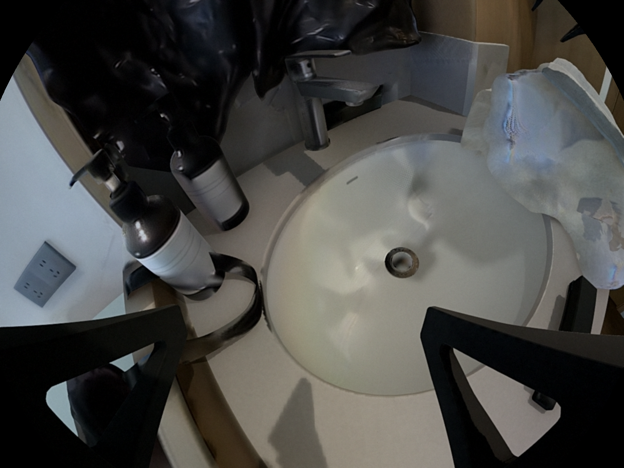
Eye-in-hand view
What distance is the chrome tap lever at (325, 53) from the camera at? About 0.197 meters.
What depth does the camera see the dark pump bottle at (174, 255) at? Its depth is about 0.170 meters.
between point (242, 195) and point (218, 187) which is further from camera Probably point (242, 195).
